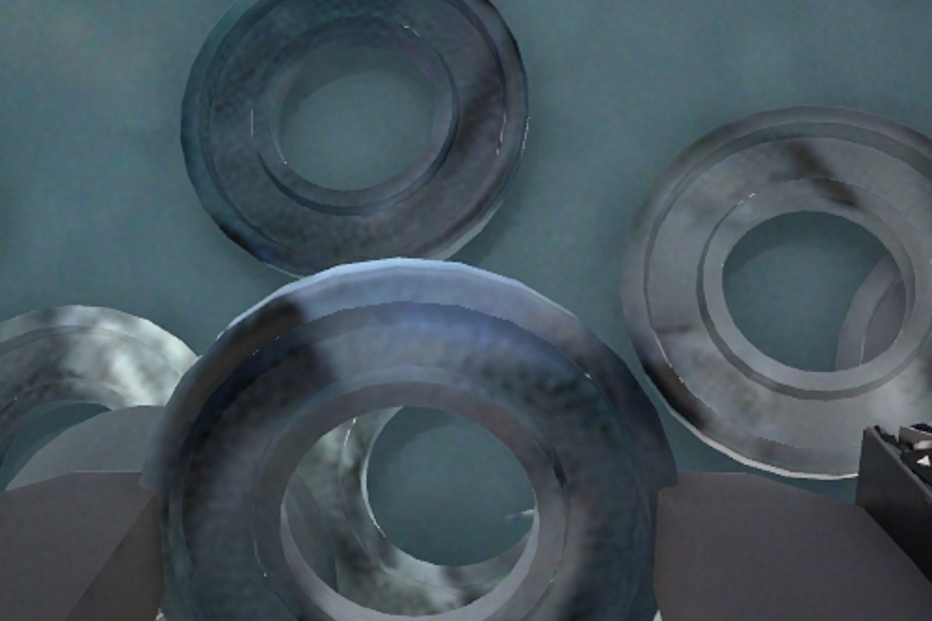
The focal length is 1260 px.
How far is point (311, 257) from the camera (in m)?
0.17
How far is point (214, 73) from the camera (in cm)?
17.5
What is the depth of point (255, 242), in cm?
16.7
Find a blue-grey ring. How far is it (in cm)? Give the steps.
Location: (255, 594)
Edges: (147, 452), (671, 452)
Apparent size = 671 - 147 = 524 px
Real size ≈ 4.5 cm
Distance from the camera = focal length × real size / apparent size = 1260 × 4.5 / 524 = 10.8 cm
